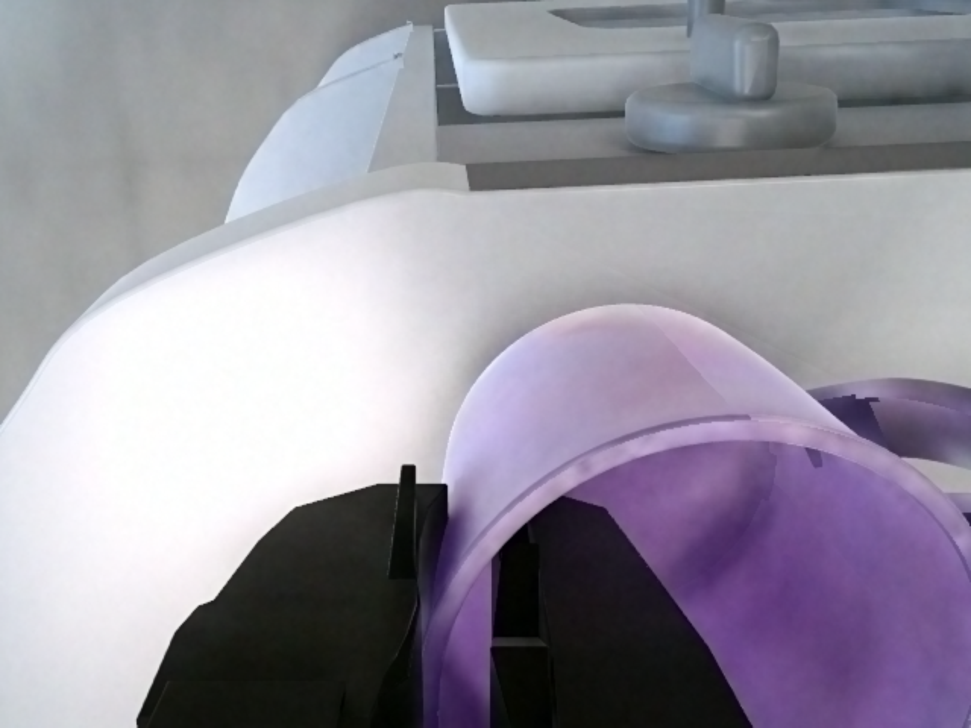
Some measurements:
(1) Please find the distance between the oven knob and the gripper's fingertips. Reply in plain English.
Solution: The distance separating the oven knob from the fingertips is 0.098 m.
